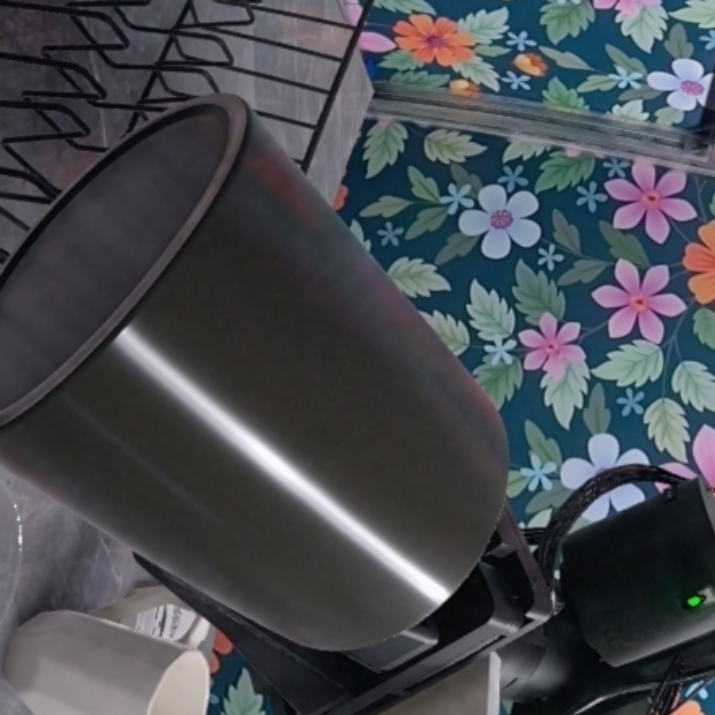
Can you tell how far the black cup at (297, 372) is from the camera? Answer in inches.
5.2 in
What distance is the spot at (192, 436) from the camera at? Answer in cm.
12.6 cm
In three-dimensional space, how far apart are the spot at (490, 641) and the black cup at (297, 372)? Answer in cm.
12.5 cm
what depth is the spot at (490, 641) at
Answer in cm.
21.7 cm
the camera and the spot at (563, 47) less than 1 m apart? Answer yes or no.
yes
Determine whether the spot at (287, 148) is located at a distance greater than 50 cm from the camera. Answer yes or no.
yes
